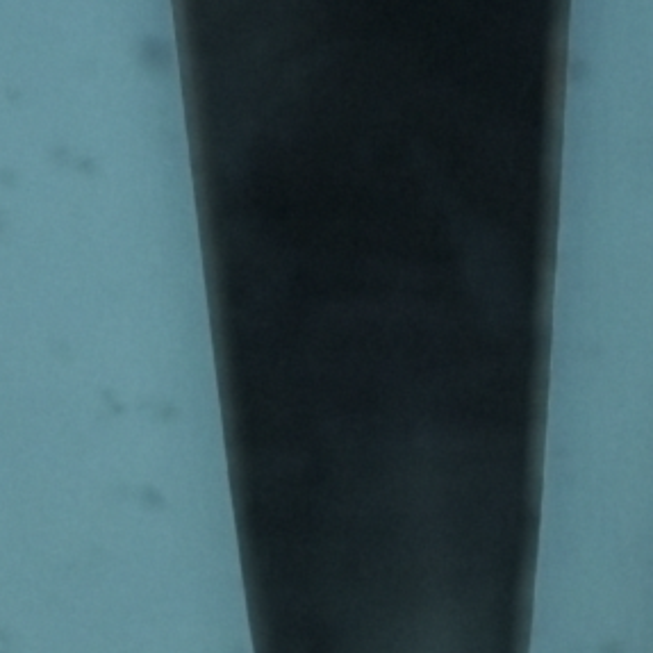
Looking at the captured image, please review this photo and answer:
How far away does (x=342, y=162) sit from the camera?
0.244ft

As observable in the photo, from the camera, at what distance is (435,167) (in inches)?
2.92

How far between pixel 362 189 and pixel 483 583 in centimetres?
2.6

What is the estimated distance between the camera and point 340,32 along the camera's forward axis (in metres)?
0.071

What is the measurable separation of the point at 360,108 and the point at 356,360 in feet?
0.046

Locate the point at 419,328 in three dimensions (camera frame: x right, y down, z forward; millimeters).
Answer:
(5, 0, 79)

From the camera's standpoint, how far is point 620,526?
119mm

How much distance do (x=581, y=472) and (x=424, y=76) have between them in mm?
52

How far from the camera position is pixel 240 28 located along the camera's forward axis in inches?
2.81

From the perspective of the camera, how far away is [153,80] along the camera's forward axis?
4.08 inches

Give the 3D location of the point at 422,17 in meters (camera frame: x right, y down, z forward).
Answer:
(0.004, -0.014, 0.070)

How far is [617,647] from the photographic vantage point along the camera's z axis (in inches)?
4.92

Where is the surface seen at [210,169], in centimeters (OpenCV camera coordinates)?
(-0.5, -0.7, 7.5)

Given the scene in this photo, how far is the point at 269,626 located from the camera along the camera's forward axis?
91 mm

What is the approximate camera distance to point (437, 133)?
2.89 inches
